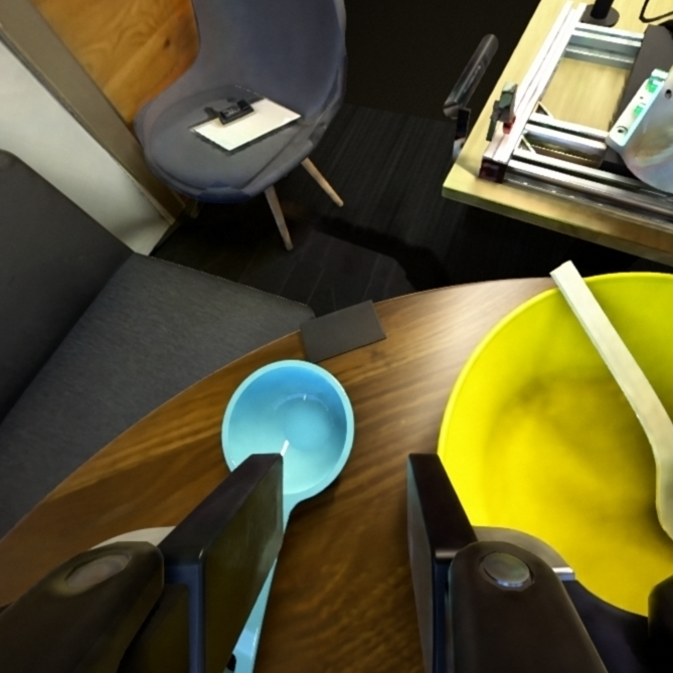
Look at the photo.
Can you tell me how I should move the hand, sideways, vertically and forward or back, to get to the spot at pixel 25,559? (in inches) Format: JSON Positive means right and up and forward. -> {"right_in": -6.9, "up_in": -3.2, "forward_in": 3.9}
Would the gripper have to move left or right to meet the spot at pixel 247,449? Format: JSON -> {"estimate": "left"}
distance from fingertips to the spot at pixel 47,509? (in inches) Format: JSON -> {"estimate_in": 8.3}
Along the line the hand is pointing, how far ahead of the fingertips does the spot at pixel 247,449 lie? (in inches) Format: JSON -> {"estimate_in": 3.7}
